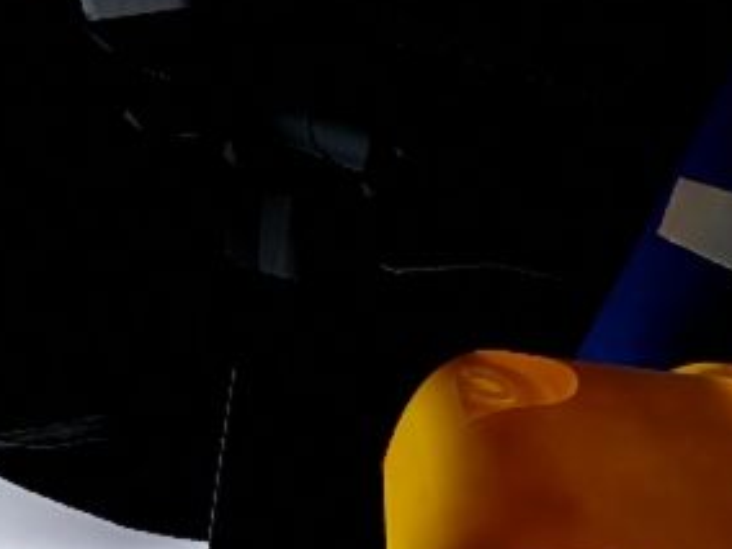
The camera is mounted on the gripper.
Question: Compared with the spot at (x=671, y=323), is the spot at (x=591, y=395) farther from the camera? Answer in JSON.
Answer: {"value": false}

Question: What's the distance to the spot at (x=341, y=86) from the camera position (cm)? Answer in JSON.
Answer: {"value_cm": 33.8}

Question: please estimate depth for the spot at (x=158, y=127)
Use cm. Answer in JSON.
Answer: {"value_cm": 35.0}

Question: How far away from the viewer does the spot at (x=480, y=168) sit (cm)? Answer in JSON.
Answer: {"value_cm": 33.5}

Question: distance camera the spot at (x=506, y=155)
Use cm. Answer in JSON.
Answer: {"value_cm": 34.7}

